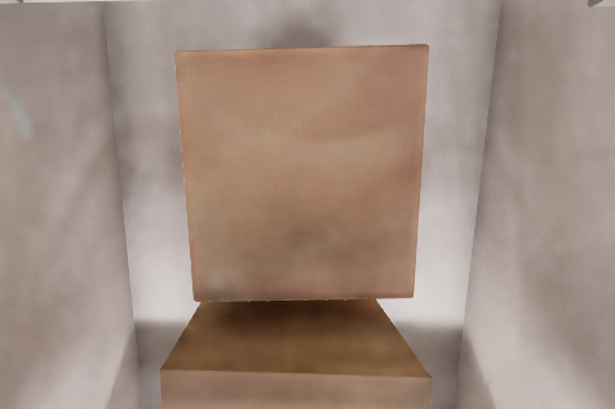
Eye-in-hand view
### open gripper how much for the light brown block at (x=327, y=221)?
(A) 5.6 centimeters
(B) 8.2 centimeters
A

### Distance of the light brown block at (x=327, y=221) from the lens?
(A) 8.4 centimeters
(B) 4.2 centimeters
A

